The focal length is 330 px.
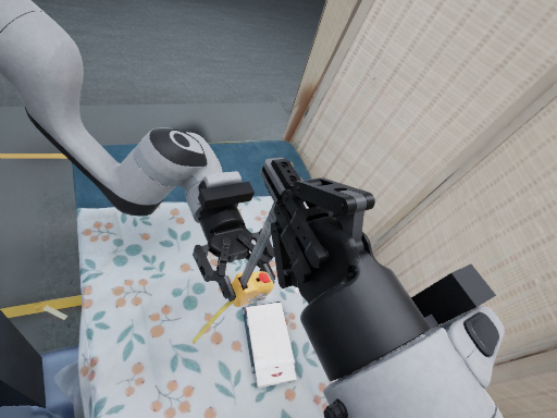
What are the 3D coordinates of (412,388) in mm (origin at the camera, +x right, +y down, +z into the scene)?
(69, 92, 168)

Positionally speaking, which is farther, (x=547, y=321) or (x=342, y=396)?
(x=547, y=321)

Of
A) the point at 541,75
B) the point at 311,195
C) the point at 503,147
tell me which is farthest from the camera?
the point at 503,147

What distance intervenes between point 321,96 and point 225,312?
74.2 centimetres

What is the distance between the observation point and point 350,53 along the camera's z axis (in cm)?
95.6

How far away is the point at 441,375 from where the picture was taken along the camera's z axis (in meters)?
0.17

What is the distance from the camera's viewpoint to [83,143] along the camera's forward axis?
550 mm

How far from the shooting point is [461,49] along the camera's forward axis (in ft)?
2.55

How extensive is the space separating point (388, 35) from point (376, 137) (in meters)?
0.28

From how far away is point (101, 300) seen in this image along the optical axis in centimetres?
69.3

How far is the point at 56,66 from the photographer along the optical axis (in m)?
0.47

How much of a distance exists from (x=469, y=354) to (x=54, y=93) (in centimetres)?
59.4

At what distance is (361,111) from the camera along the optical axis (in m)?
1.01

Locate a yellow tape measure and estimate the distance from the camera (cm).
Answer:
(251, 281), 49.7 cm

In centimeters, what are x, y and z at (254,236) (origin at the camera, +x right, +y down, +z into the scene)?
(-4.5, 5.1, 59.9)

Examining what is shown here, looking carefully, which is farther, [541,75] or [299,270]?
[541,75]

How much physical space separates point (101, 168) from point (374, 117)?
30.28 inches

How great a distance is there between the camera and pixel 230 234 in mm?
577
